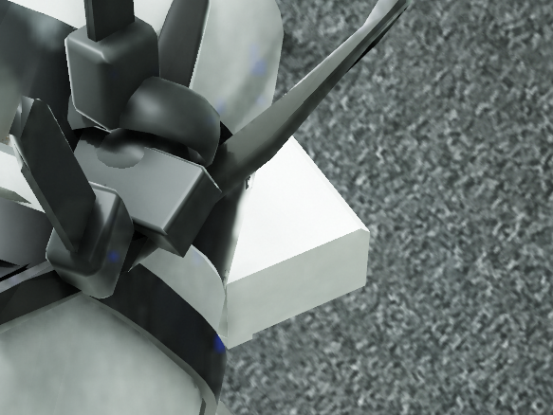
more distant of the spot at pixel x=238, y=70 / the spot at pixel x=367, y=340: The spot at pixel x=367, y=340
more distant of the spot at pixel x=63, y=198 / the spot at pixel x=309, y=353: The spot at pixel x=309, y=353
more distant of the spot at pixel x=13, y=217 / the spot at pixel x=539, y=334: The spot at pixel x=539, y=334
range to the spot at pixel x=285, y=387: 4.3 ft
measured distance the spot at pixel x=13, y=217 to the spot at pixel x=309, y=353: 3.7 ft
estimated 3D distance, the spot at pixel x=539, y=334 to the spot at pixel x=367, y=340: 0.5 ft
